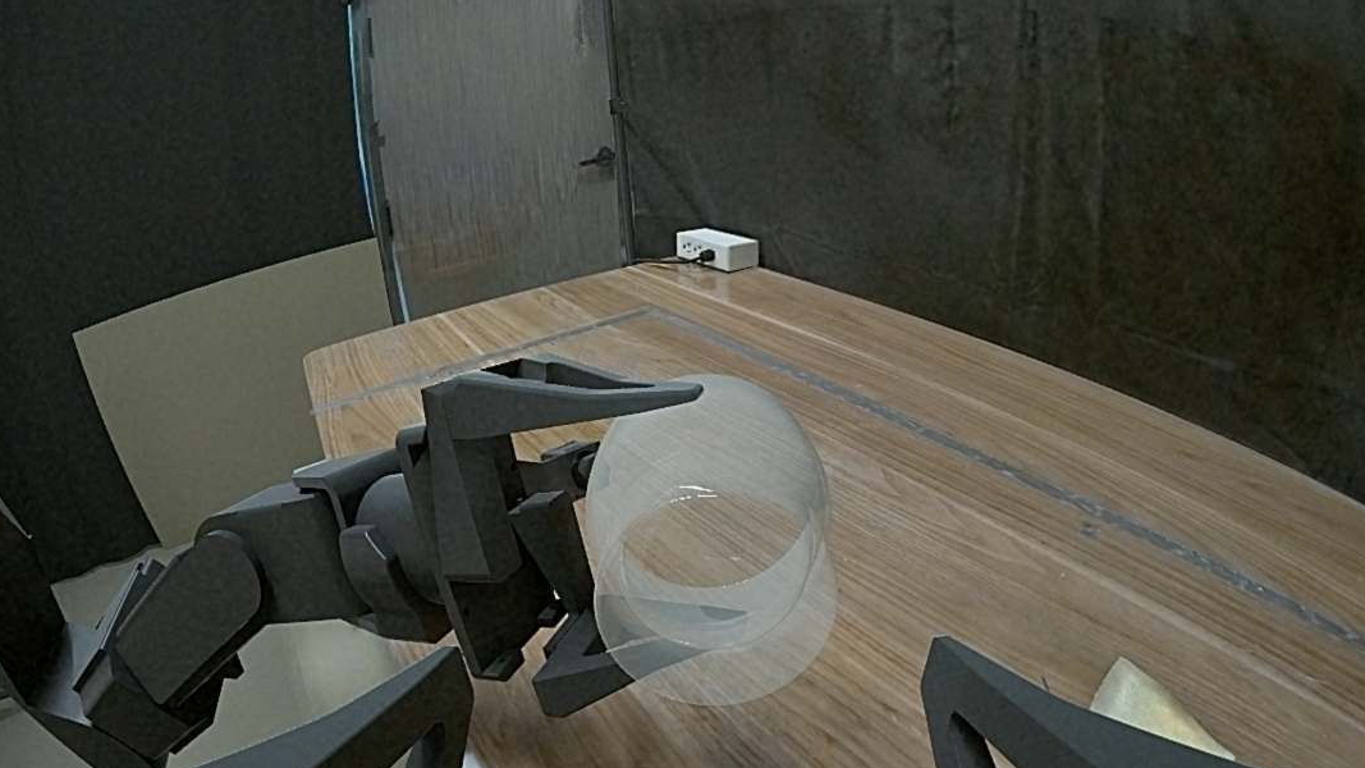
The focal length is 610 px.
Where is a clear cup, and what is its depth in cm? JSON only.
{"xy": [695, 607], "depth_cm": 13.2}
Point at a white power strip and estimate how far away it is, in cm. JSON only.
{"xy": [736, 247], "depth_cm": 97.4}
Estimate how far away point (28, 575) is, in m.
0.22
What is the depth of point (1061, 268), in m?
0.59
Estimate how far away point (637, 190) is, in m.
1.14
